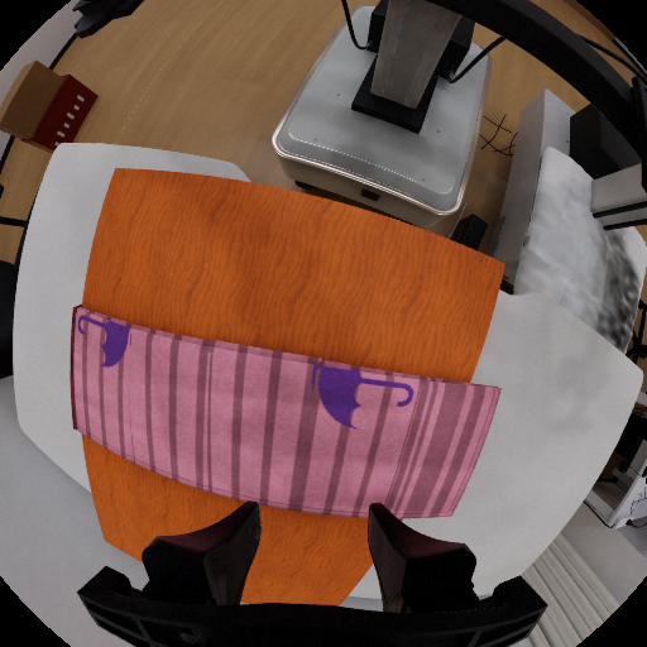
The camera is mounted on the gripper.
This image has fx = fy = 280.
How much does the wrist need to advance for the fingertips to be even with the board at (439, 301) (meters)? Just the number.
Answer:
0.063
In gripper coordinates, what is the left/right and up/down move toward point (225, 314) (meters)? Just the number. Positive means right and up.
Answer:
[-0.068, 0.118]
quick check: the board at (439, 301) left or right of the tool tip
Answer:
right
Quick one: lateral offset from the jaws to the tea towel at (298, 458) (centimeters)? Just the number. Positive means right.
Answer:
-1.4
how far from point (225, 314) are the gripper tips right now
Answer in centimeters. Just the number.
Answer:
15.2
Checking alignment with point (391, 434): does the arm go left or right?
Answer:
right
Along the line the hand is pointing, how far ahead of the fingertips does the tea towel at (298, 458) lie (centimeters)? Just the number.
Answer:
8.2
